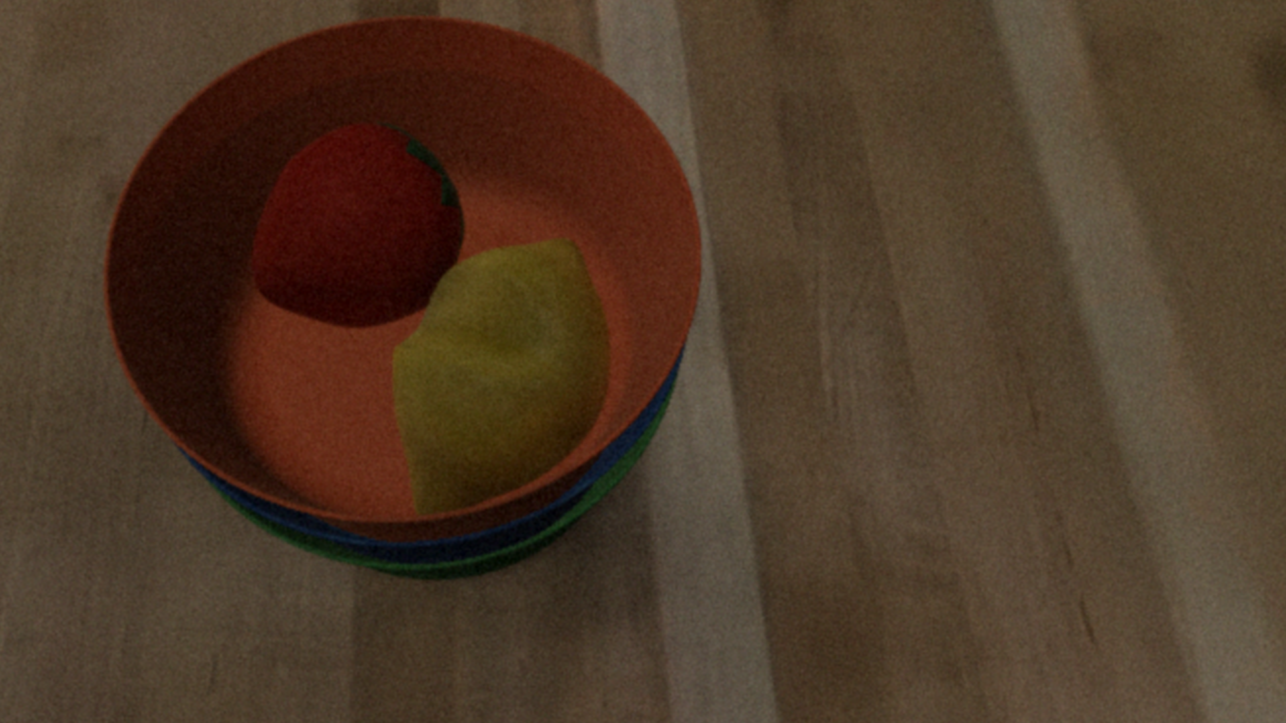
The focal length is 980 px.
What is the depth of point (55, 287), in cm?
28.4
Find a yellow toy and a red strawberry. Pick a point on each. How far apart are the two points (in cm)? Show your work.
Yellow toy: pixel (470, 441), depth ~ 19.3 cm
Red strawberry: pixel (383, 201), depth ~ 20.5 cm
Difference across the image ~ 5.4 cm
Depth difference = 20.5 - 19.3 = 1.2 cm
Total distance = sqrt(difference across the image**2 + depth difference**2) = sqrt(5.4**2 + 1.2**2) = 5.5 cm
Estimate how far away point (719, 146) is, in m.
0.306
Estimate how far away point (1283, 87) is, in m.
0.318
